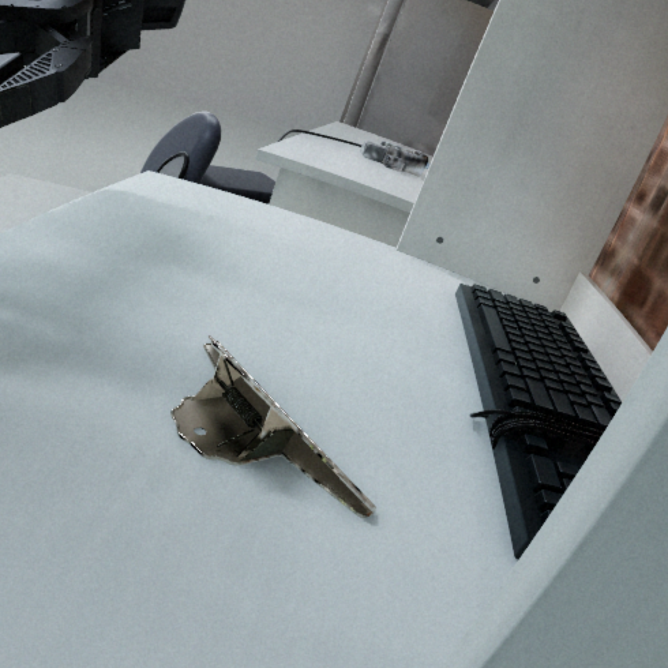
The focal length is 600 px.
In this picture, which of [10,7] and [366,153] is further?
[366,153]

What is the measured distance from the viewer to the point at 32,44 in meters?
0.406

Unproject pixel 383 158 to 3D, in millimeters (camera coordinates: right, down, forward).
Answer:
(138, -513, 1713)

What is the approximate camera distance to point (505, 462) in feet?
1.232

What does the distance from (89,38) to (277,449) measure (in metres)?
0.323

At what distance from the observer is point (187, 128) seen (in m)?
1.880

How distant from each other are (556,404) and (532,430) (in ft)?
0.209

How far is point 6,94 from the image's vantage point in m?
0.327

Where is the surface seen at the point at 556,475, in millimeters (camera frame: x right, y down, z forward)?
(141, 85, 355)

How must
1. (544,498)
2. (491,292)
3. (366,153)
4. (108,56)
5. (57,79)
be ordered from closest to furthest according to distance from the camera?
(544,498)
(57,79)
(108,56)
(491,292)
(366,153)

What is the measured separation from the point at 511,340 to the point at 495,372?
7.9cm

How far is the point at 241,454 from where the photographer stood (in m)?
0.314

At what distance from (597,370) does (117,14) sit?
56.5 cm

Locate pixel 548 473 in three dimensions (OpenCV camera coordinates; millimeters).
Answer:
(135, 84, 355)

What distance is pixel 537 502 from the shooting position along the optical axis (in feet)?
1.092

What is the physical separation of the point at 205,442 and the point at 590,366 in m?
0.401

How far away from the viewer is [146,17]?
1.812 feet

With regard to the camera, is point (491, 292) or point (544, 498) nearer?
point (544, 498)

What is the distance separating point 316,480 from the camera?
1.035ft

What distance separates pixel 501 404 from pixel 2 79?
1.395 feet

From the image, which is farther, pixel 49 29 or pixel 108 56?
pixel 108 56

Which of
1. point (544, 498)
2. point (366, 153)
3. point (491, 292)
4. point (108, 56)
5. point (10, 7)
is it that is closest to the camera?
point (544, 498)

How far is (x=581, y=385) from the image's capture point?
503mm
